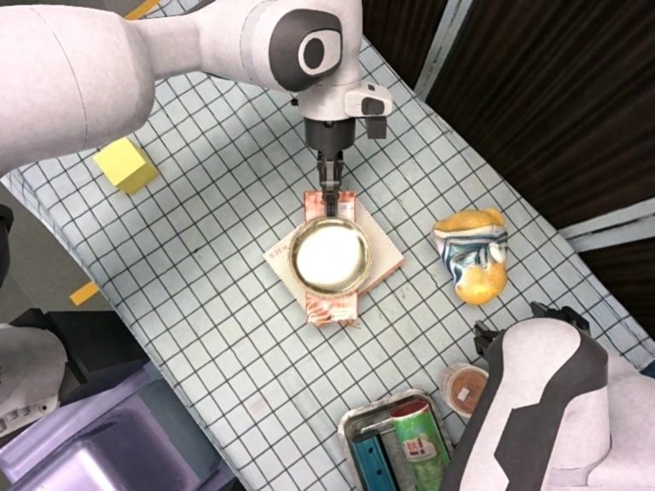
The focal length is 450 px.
Q1. Which sits further from the lens, the spot at pixel (8, 118) or the spot at pixel (167, 474)?
A1. The spot at pixel (167, 474)

Q2. What's the length of the vector from the green can at pixel (434, 466) to the round metal plate at pixel (321, 262)?
A2. Roughly 38 centimetres

Q3. What's the distance between the yellow plush toy at pixel (480, 266) and the dark teal block at pixel (371, 458)?
A3. Roughly 37 centimetres

Q4. camera to the clear plastic jar at pixel (449, 370) distance pls
A4. Roughly 78 centimetres

Q5. Estimate the camera's range to the round metal plate at pixel (321, 262).
A5. Roughly 74 centimetres

Q6. what is distance of the green can at pixel (434, 466) to the camera
A6. Roughly 72 centimetres

Q7. How far into the scene is the dark teal block at pixel (371, 458), counting from the camera?
A7. Roughly 74 centimetres

